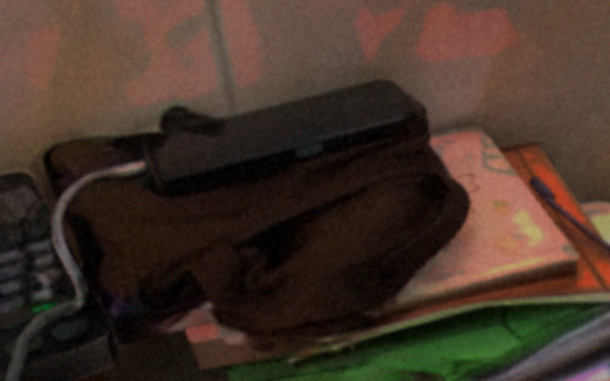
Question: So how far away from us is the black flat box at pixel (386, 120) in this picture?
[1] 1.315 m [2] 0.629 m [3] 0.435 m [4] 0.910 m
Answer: 2

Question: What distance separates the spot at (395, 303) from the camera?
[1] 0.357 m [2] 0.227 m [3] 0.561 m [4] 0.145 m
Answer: 3

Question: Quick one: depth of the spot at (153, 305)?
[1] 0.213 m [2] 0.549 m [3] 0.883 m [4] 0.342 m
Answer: 2

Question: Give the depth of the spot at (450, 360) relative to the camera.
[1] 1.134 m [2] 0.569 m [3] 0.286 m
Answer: 2

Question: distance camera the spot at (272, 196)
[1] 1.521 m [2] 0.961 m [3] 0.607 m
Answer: 3

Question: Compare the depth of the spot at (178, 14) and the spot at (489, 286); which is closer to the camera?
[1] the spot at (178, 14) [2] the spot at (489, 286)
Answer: 2

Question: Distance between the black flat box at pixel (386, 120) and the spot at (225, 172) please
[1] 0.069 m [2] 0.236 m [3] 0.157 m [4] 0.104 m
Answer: 4

